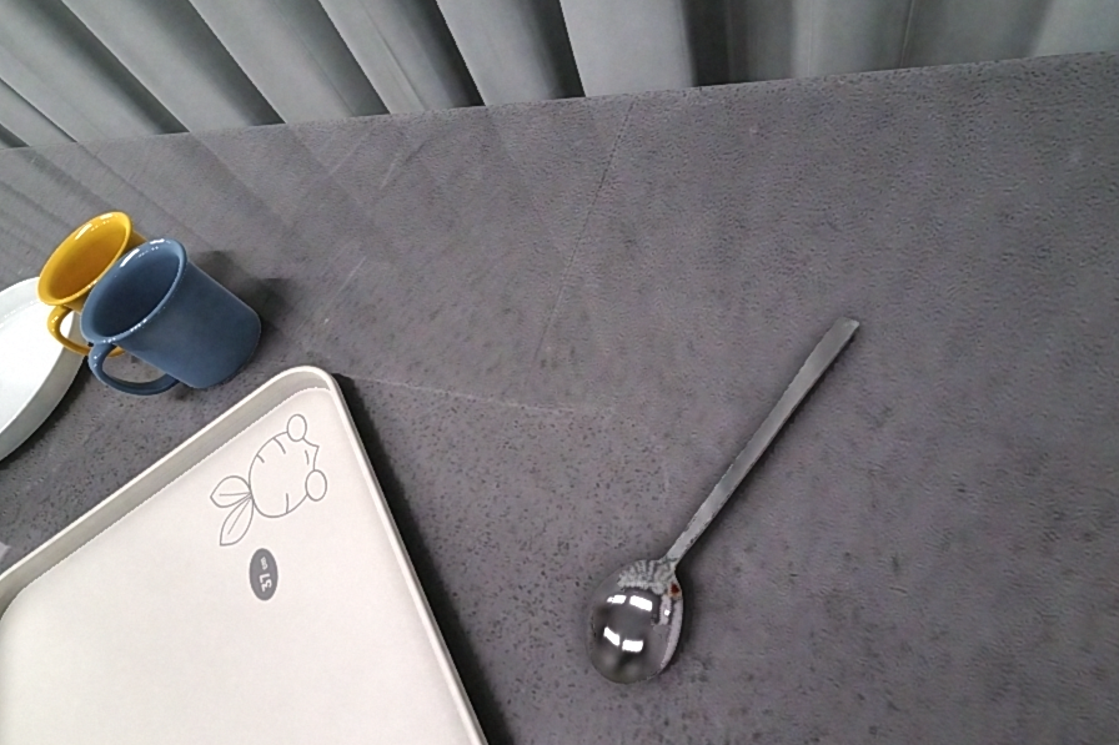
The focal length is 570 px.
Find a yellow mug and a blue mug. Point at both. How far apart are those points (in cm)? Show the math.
Yellow mug: at (63, 276), depth: about 38.3 cm
Blue mug: at (149, 300), depth: about 36.8 cm
Offset in the image plane: about 7.2 cm
Depth offset = 38.3 - 36.8 = 1.5 cm
Total distance = sqrt(offset in the image plane^2 + depth offset^2) = sqrt(7.2^2 + 1.5^2) = 7.4 cm
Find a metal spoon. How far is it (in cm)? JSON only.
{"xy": [647, 639], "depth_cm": 20.8}
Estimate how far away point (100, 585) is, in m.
0.324
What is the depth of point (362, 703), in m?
0.244
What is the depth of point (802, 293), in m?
0.263
